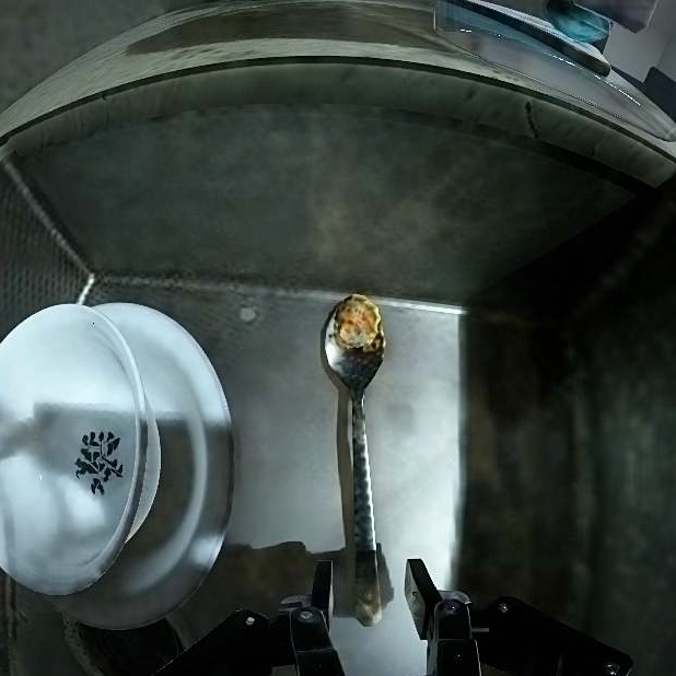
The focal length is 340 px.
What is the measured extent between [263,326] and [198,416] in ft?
0.26

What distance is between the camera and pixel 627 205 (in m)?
0.12

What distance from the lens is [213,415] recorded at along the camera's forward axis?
142mm

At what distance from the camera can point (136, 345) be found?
0.565 feet

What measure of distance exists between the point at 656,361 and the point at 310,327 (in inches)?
8.09

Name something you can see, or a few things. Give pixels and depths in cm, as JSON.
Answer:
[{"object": "spoon", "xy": [348, 339], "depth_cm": 19.7}, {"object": "white bowl", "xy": [54, 503], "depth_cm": 13.7}]

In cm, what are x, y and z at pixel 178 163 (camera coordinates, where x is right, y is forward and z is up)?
(-8.1, 14.2, 8.8)

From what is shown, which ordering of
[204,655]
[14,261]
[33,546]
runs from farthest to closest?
1. [14,261]
2. [33,546]
3. [204,655]

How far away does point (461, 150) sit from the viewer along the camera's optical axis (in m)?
0.12

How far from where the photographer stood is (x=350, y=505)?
0.540 feet

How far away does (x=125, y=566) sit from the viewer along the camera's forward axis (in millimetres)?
129

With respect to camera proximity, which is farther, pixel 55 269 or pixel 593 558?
pixel 55 269

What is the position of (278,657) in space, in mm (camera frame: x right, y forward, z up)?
(-20, 76, -108)

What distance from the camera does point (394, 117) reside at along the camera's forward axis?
0.11m

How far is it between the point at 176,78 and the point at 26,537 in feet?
0.77

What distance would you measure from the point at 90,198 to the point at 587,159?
0.28 meters

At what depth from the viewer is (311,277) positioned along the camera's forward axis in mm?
216

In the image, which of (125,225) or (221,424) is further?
(125,225)
